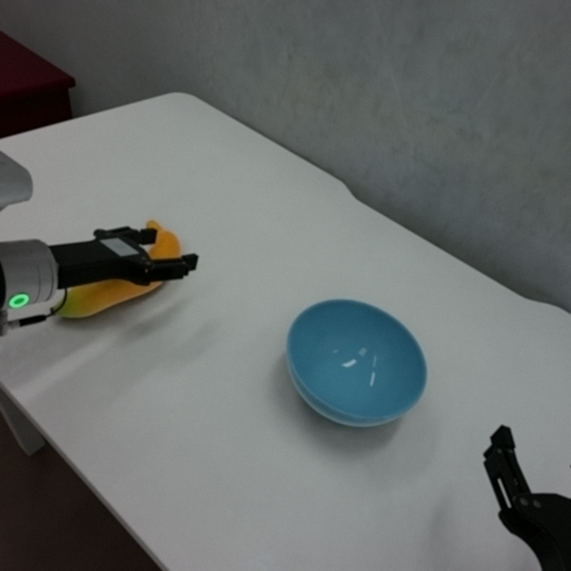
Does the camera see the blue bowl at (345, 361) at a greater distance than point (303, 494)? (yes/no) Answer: yes
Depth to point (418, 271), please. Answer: 66.8 cm or so.
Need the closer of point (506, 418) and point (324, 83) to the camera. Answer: That would be point (506, 418).
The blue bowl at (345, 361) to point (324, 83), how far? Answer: 48.4 cm
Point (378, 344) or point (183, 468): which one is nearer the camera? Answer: That would be point (183, 468).
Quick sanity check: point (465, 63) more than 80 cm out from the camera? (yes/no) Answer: no
